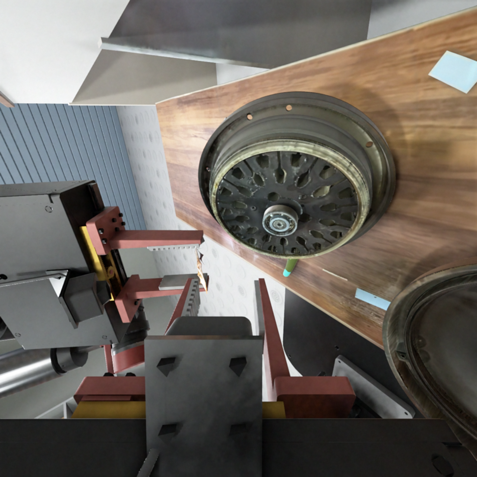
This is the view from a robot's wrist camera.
<question>In the wrist view, how should the gripper be shifted to sit in line with the long light-blue strip @ column 381, row 301? A rough figure will do.</question>
<answer>Needs 19 centimeters right and 10 centimeters down to point at the long light-blue strip @ column 381, row 301.</answer>
<question>Quick sanity check: is the fan motor @ column 275, row 202 closer than 5 centimeters to the end effector tips?</question>
<answer>no</answer>
<question>closest to fingertips? pixel column 334, row 148 / pixel column 427, row 211</question>
<answer>It's pixel column 334, row 148.</answer>
<question>Say whether the arm needs to shift left or right to align with pixel column 54, row 215.</question>
<answer>left</answer>
<question>Give the up/down error between the gripper's forward axis and pixel column 54, row 215, measured in the wrist camera view. A rough figure will do.</question>
<answer>Move 4 centimeters up.</answer>
<question>How far forward must the end effector still travel before its fingertips draw even with the long light-blue strip @ column 381, row 301? A rough figure will do.</question>
<answer>Around 10 centimeters to go.</answer>
